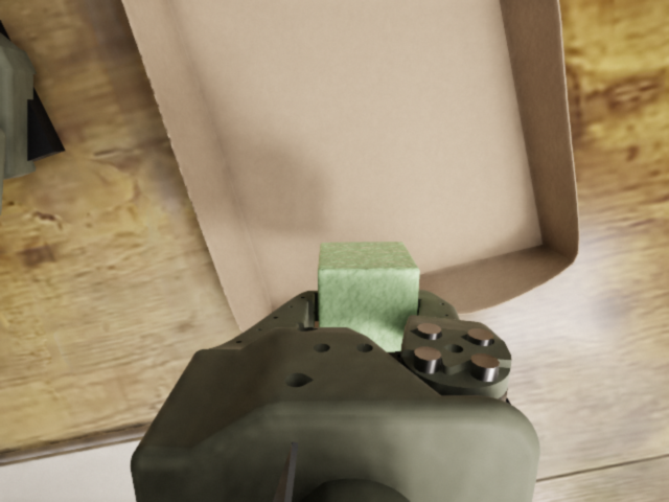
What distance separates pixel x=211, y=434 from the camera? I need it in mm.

About 64 millimetres

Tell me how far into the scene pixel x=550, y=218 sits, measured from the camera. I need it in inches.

About 8.0 inches

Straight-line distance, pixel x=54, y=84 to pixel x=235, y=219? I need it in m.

About 0.105 metres

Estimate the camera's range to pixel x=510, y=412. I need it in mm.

About 62 millimetres

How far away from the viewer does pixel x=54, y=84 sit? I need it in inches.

About 7.7 inches

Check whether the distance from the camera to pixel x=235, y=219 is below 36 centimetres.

Yes

